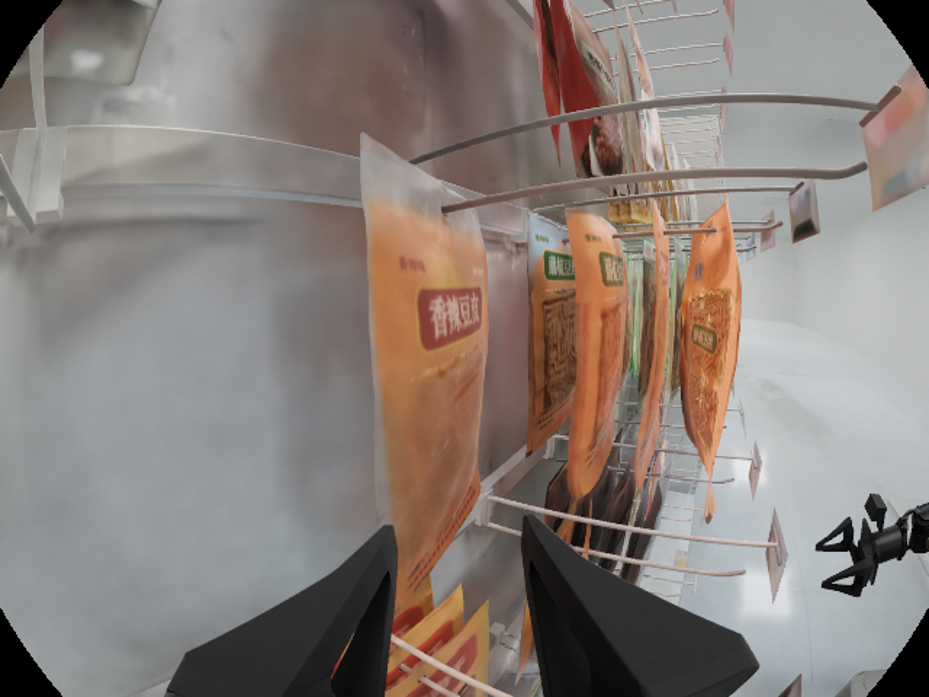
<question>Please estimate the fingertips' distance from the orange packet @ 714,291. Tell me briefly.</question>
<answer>Something like 293 mm.</answer>
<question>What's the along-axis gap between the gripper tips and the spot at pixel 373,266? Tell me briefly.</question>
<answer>About 44 mm along the axis.</answer>
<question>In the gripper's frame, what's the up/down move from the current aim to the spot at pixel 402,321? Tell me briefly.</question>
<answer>Looks like 55 mm up.</answer>
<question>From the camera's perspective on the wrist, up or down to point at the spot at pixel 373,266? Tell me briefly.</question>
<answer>Looks like up.</answer>
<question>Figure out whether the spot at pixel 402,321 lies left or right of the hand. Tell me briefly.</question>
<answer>Easy: left.</answer>
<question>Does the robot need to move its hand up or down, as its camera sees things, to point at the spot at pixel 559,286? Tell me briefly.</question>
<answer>Up.</answer>
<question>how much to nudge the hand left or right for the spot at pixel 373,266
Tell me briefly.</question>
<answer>Close to 29 mm to the left.</answer>
